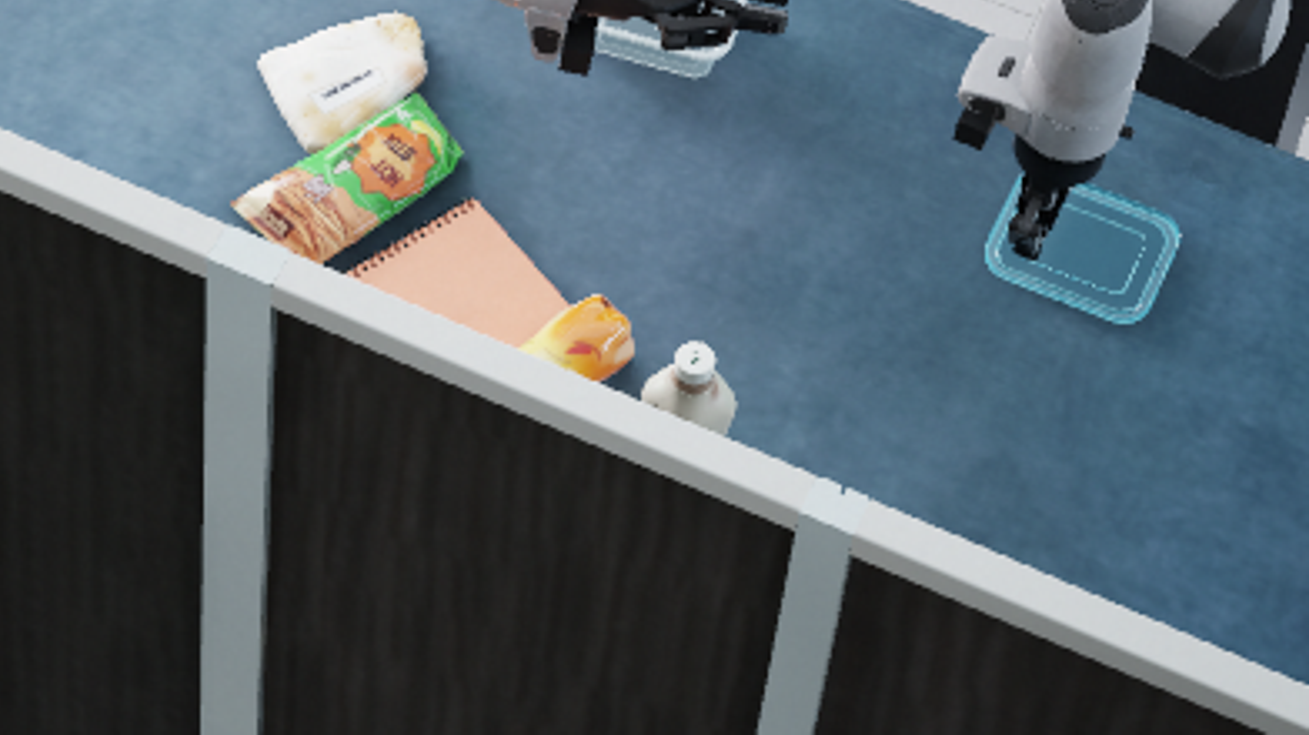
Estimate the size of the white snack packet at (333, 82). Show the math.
Physical size ≈ 14.0 cm
Opposite edges: (280, 109), (420, 39)
Size in the image = sqrt((420 - 280)^2 + (109 - 39)^2) = 157 px
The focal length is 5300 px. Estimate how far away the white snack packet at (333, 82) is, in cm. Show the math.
Distance = focal length * physical size / size in the image = 5300 * 14.0 / 157 = 472.6 cm
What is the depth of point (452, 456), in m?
3.974
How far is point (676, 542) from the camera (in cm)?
392.4
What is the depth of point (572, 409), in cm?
383.5
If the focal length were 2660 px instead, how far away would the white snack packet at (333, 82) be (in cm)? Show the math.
Distance = focal length * physical size / size in the image = 2660 * 14.0 / 157 = 237.2 cm
